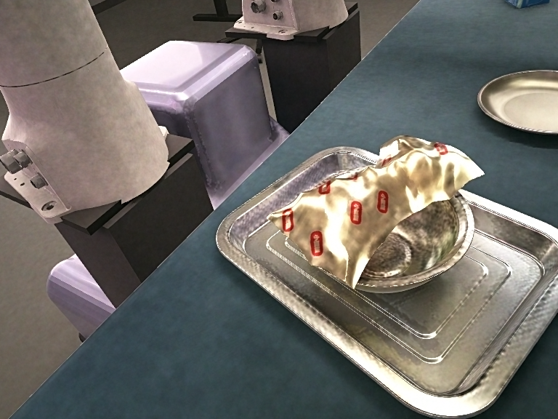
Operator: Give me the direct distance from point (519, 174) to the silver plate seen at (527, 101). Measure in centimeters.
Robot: The distance is about 13.6 cm.
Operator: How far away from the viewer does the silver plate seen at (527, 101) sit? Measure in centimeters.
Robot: Around 47.3 cm.
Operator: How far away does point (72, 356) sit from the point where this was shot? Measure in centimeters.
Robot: I'd say 32.2 cm.
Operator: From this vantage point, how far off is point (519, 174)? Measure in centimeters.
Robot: I'd say 38.8 cm.
